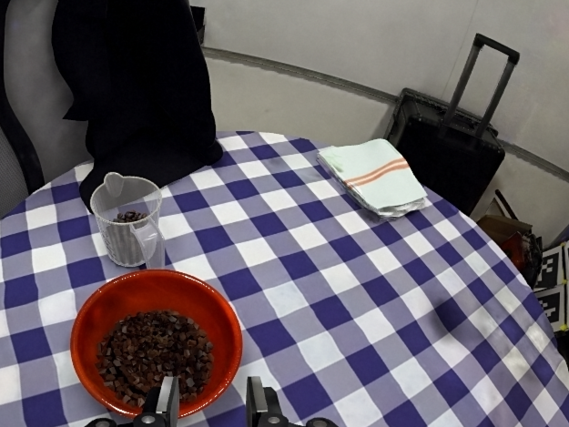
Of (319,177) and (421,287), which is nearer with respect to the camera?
(421,287)

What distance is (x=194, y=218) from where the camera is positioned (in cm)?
53.0

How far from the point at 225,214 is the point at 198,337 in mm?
210

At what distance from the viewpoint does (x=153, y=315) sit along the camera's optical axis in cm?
38.1

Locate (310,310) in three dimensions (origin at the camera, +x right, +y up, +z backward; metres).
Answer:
(0.034, -0.117, -0.462)

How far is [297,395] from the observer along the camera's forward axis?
1.232 ft

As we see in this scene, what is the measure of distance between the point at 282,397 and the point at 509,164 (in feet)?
5.461

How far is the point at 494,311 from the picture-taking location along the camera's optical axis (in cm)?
53.1

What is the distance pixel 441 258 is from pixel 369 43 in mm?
1092

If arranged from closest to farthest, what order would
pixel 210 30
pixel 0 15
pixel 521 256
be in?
pixel 0 15 < pixel 521 256 < pixel 210 30

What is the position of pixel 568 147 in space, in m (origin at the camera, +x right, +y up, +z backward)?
(1.314, 0.321, -1.440)

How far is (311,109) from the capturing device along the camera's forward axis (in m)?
1.646

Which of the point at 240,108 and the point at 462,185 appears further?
the point at 240,108

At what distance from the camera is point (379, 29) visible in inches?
53.36

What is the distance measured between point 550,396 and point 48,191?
815 mm

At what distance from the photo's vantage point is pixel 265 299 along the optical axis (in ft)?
1.503

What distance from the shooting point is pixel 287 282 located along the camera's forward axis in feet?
1.589
